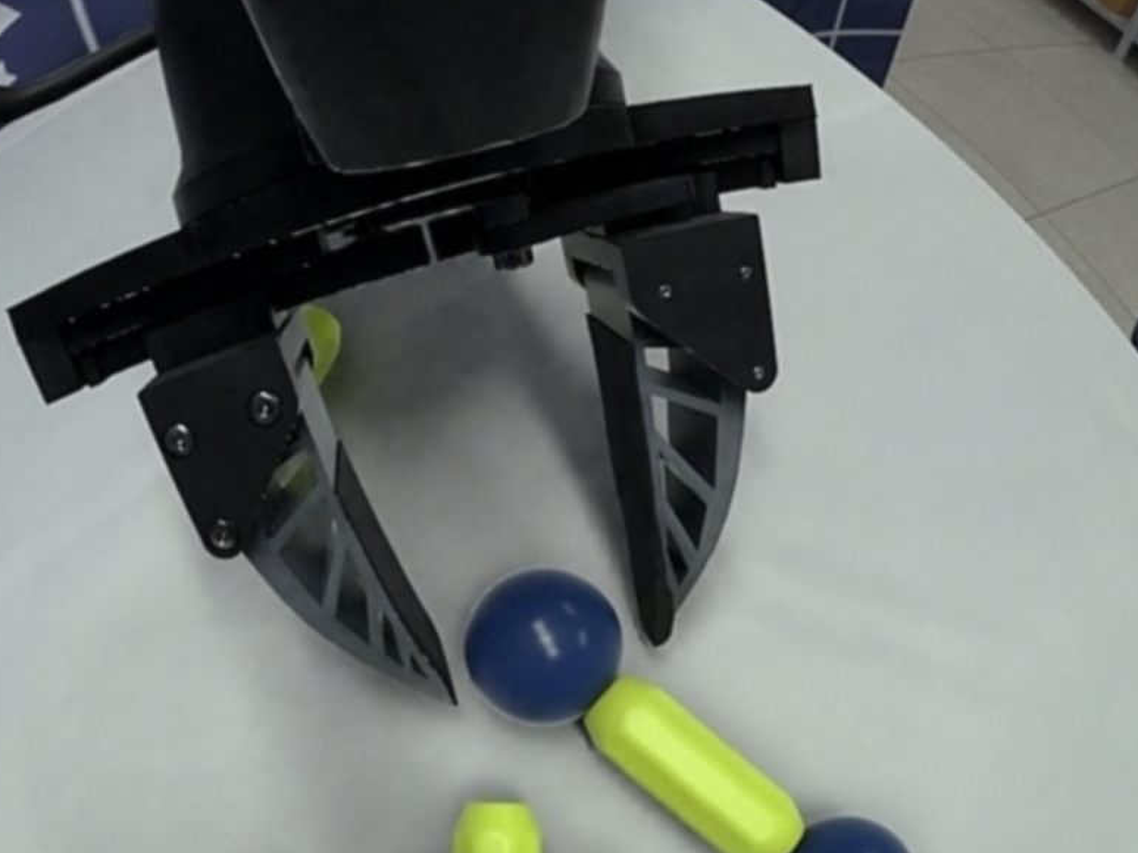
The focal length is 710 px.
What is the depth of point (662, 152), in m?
0.112
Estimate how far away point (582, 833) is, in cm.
15.3
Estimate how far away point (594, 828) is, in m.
0.154
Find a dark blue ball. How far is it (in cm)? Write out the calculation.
Position in the image: (541, 647)
Edges: (486, 702), (599, 589)
Size in pixels = √((599 - 486)² + (702 - 589)²) = 160 px
Actual size ≈ 3.3 cm
Distance from the camera = focal length · actual size / size in pixels = 710 · 3.3 / 160 = 14.6 cm
